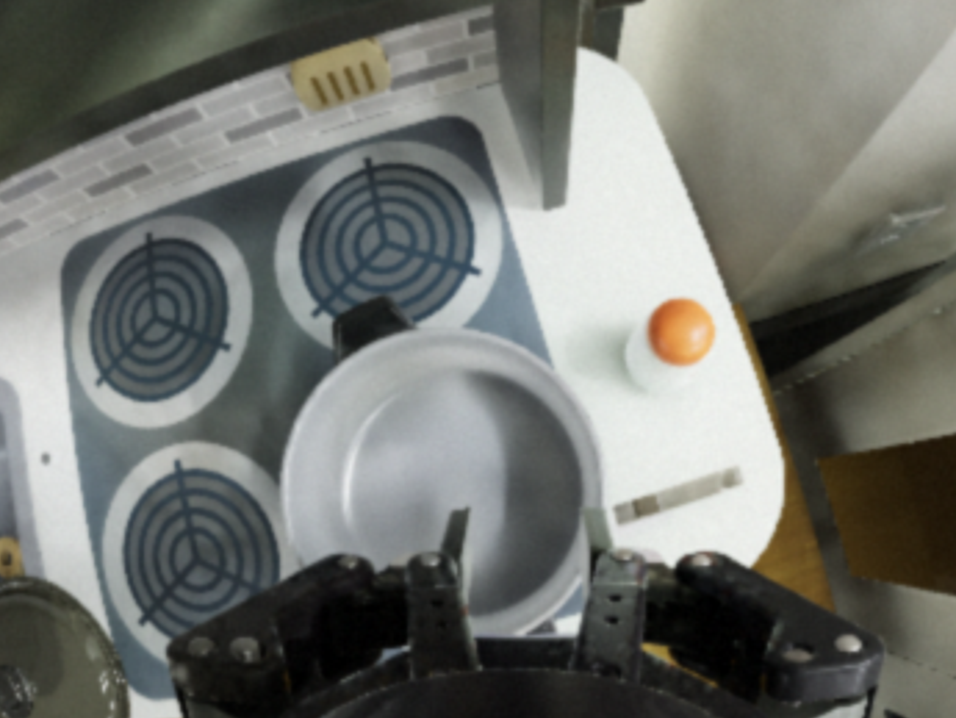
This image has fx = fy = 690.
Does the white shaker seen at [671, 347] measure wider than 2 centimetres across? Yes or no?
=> Yes
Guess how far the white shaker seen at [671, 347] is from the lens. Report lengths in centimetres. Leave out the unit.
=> 26.4
